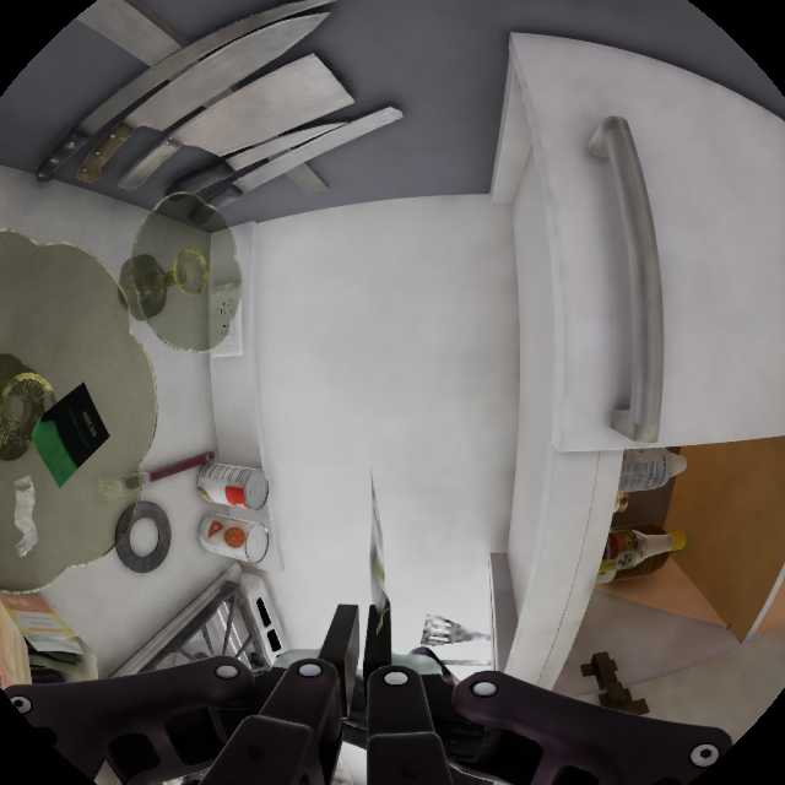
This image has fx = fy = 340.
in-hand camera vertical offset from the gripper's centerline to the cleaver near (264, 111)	35.1 centimeters up
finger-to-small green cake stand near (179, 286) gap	41.6 centimeters
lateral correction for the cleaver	left
